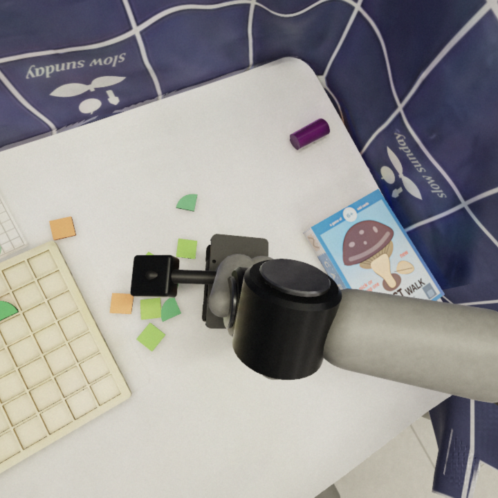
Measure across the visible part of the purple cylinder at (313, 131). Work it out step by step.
True size ≈ 6.3 cm
Edge pixels: (291, 143), (328, 123)
Apparent size = √((328 - 291)² + (143 - 123)²) = 42 px
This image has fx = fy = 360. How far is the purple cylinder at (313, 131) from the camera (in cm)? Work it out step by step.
Depth = focal length × true size / apparent size = 360 × 6.3 / 42 = 54.0 cm
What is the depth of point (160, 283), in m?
0.356
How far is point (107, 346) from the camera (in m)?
0.453
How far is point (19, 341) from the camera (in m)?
0.433
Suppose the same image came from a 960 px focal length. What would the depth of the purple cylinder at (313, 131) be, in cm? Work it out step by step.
Depth = focal length × true size / apparent size = 960 × 6.3 / 42 = 144.0 cm
